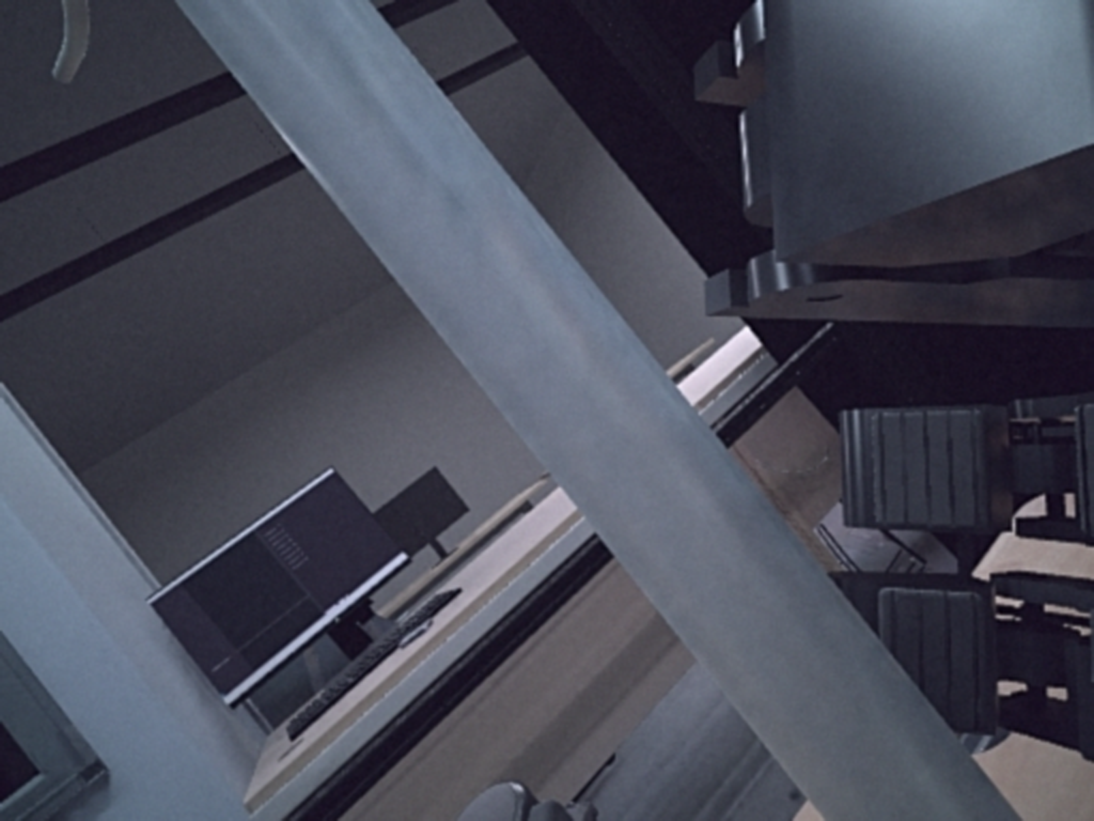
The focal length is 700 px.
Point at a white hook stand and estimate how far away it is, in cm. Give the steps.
Position in the image: (528, 291)
Endpoints: (538, 459), (658, 363)
Apparent size = sqrt((658 - 538)^2 + (459 - 363)^2) = 154 px
Actual size: about 1.8 cm
Depth = focal length * actual size / apparent size = 700 * 1.8 / 154 = 8.2 cm
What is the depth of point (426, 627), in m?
1.420
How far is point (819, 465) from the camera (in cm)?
166.7
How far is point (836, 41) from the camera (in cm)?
4.6
